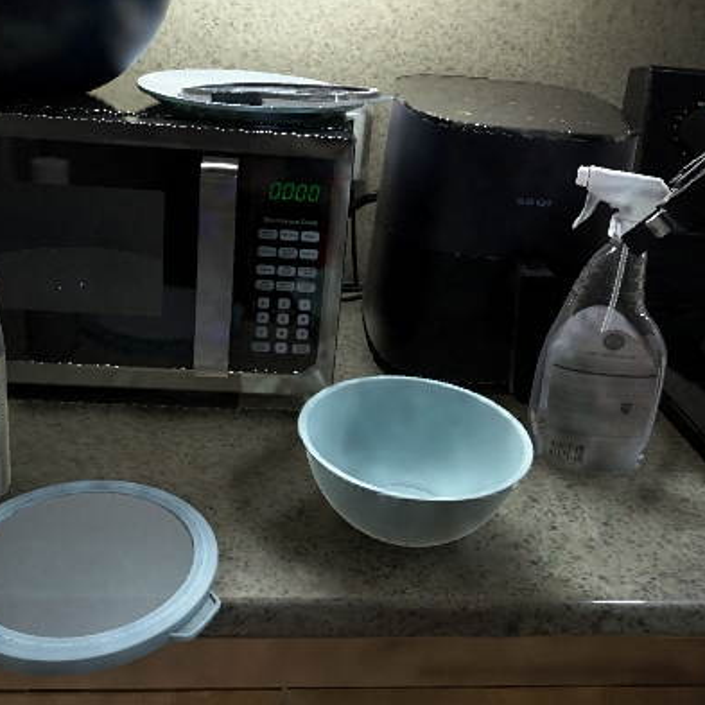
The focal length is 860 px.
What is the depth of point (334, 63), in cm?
108.2
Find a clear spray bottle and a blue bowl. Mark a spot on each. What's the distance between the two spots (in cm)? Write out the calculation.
Clear spray bottle: pixel (591, 338), depth ~ 75.6 cm
Blue bowl: pixel (424, 452), depth ~ 75.2 cm
Offset across the image ~ 17.8 cm
Depth offset = 75.6 - 75.2 = 0.4 cm
Total distance = sqrt(offset across the image**2 + depth offset**2) = sqrt(17.8**2 + 0.4**2) = 17.8 cm
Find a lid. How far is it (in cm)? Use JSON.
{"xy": [139, 574], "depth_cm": 59.3}
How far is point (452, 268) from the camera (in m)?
0.873
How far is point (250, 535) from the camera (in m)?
0.664
